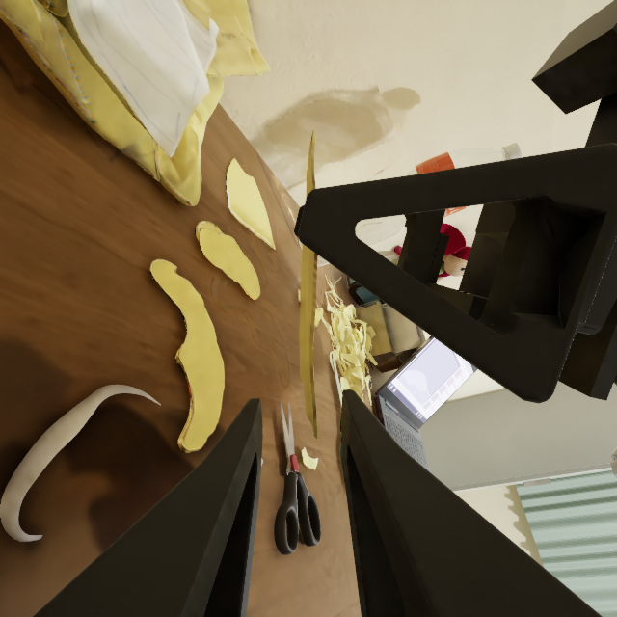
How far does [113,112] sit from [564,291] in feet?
0.96

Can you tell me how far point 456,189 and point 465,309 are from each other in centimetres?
7.1

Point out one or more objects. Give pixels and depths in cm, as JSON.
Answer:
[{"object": "black handled scissors", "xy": [298, 499], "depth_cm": 35.8}, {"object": "white sheet", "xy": [130, 50], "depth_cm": 23.8}, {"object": "long curled white offcut", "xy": [44, 444], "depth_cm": 17.3}]

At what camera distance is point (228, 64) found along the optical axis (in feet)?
1.14

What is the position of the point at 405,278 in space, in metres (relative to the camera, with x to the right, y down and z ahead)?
(0.027, -0.008, 0.107)

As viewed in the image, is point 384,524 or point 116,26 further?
point 116,26

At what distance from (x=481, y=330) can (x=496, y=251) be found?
0.10 meters

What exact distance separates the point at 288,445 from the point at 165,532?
1.063 feet

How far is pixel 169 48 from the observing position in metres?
0.27

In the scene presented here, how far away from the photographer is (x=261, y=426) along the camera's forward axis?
0.11m

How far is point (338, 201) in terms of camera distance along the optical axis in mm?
106

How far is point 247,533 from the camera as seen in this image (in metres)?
0.09

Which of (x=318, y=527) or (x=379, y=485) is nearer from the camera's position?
(x=379, y=485)

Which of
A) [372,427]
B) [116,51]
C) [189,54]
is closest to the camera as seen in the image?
[372,427]

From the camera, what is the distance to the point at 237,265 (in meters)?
0.40

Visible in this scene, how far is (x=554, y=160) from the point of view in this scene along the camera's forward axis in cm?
9.5

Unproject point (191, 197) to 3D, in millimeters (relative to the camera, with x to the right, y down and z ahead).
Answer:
(-99, -94, 330)

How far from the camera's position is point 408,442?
807 millimetres
